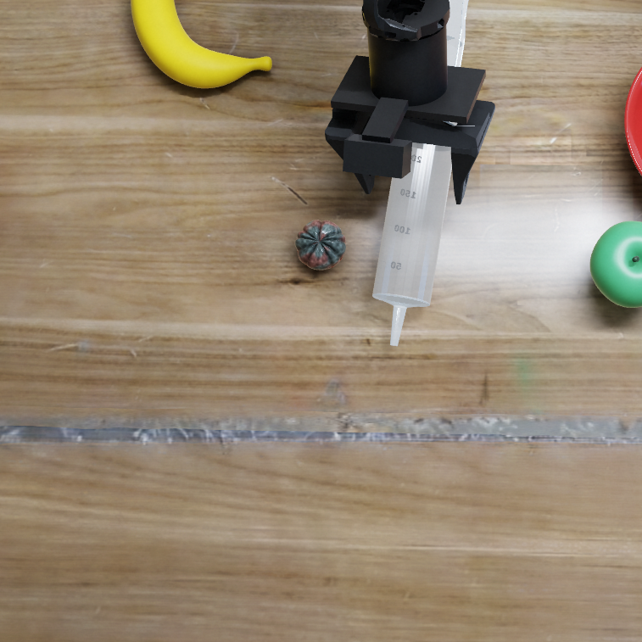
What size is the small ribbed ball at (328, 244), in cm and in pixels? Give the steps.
Actual size: about 4.1 cm
Edges: (295, 244), (346, 244)
Size in the image = 346 - 295 = 51 px
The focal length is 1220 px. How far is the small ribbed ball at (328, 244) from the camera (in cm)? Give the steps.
Distance = focal length * actual size / size in the image = 1220 * 4.1 / 51 = 98.1 cm
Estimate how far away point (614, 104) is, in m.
1.030
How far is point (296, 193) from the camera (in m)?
1.016
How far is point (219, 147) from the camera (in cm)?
102.4
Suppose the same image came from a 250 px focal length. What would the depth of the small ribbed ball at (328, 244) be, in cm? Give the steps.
Distance = focal length * actual size / size in the image = 250 * 4.1 / 51 = 20.1 cm
